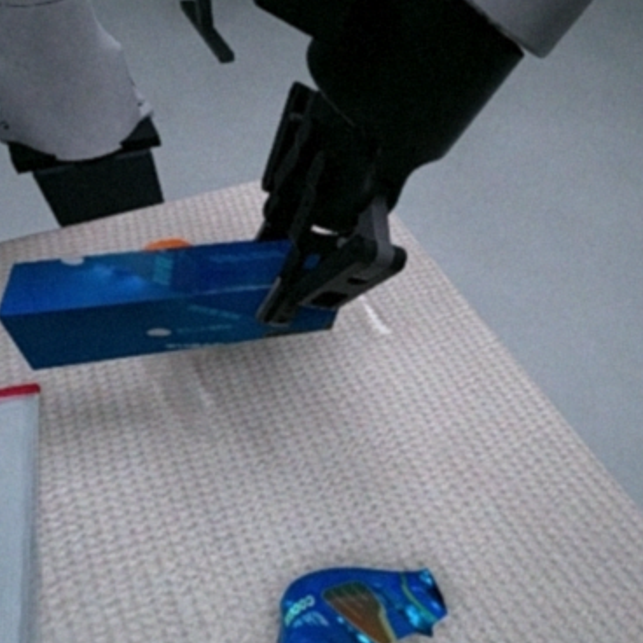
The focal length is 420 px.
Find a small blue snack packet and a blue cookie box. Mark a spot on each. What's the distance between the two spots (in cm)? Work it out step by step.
Small blue snack packet: pixel (404, 603), depth ≈ 27.4 cm
Blue cookie box: pixel (159, 311), depth ≈ 24.3 cm
Gap across the image ≈ 23.6 cm
Depth gap = 27.4 − 24.3 = 3.1 cm
Straight-line distance = √(gap across the image² + depth gap²) = √(23.6² + 3.1²) = 23.8 cm
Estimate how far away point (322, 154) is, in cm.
18.9
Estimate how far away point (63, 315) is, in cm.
23.0
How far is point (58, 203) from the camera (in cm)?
53.4
